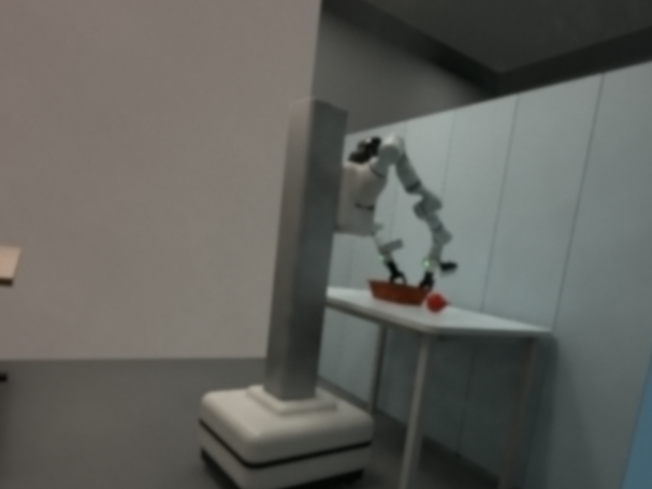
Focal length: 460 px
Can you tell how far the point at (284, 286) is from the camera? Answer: 1.79 metres
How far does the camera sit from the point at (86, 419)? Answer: 2.28 metres
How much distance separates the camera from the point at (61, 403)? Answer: 2.46 metres
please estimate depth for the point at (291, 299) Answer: 1.74 metres
